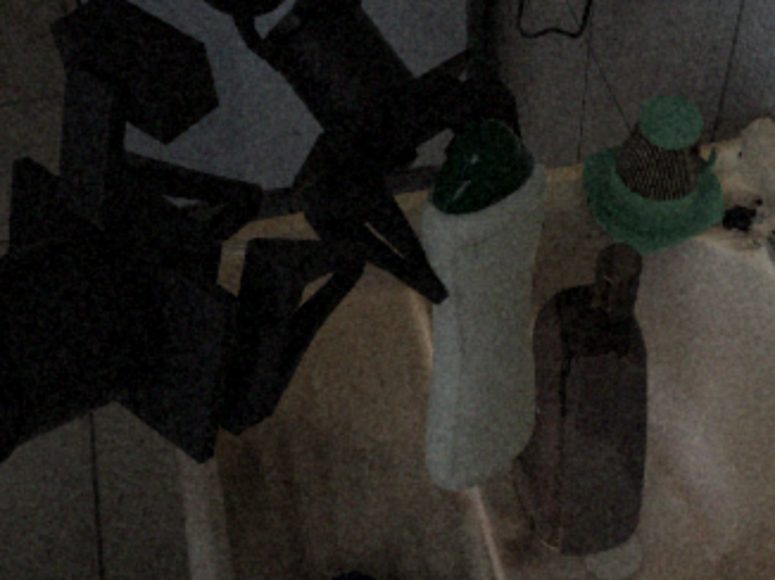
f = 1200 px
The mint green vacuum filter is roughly 0.112 m across.
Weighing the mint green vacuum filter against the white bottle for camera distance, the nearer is the white bottle.
